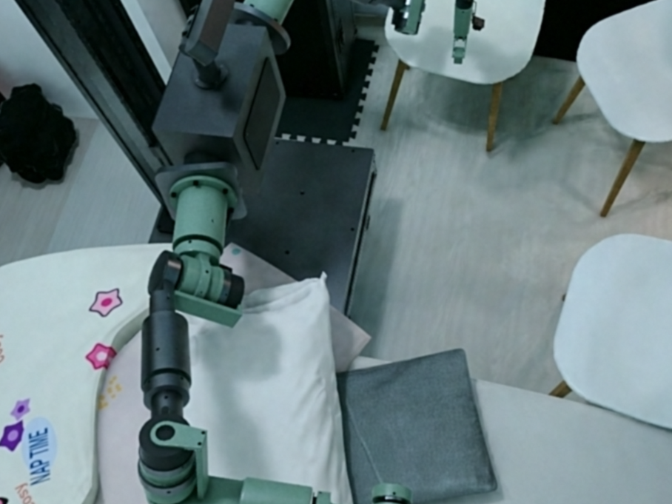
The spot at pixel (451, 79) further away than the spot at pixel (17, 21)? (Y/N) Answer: Y
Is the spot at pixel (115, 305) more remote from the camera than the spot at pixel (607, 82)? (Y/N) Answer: N
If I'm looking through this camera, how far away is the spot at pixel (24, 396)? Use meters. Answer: 1.49
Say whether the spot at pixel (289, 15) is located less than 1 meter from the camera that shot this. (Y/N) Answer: N
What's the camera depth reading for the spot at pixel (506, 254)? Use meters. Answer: 2.15
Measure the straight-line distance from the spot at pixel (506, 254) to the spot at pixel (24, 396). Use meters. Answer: 1.43
